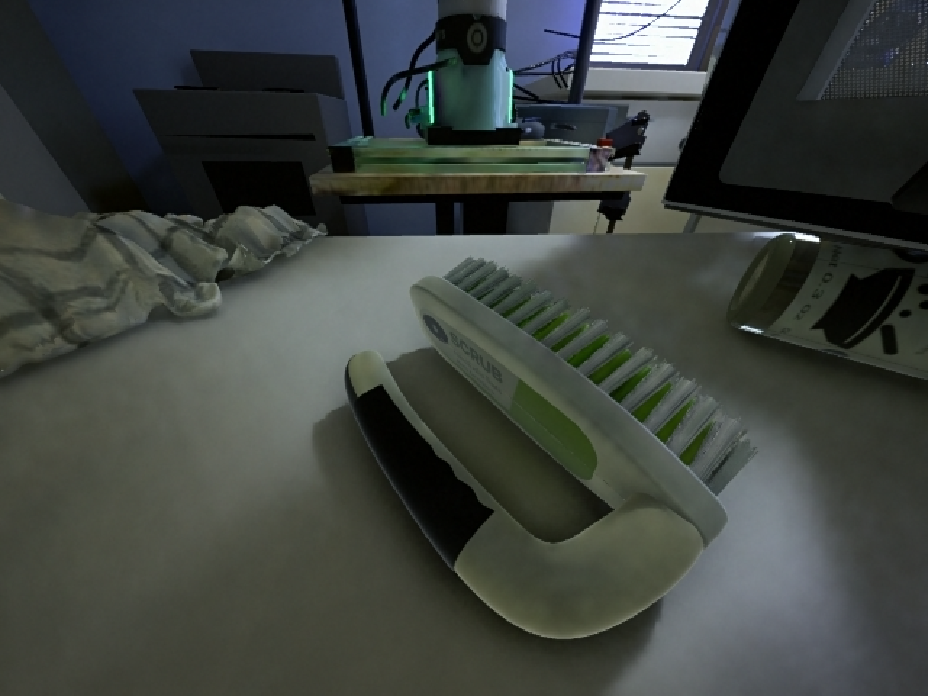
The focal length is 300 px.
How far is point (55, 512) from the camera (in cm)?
7.5
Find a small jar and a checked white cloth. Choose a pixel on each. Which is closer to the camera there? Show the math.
Small jar: at (869, 282), depth ≈ 10.6 cm
Checked white cloth: at (81, 282), depth ≈ 12.8 cm
Compare the depths: 10.6 < 12.8
Closer to the camera: small jar
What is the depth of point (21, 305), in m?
0.115
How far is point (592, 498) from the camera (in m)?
0.079
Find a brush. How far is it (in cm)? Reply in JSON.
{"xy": [583, 424], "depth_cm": 6.2}
